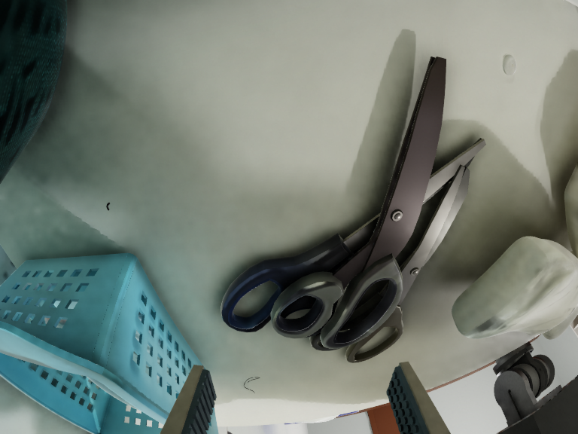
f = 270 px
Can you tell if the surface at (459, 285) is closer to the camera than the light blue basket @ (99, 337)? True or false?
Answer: false
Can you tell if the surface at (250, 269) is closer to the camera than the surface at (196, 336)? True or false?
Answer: true
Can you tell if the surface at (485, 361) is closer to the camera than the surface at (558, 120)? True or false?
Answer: false
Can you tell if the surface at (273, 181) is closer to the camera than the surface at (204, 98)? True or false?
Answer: false
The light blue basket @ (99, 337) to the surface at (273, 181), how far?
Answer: 0.110 m
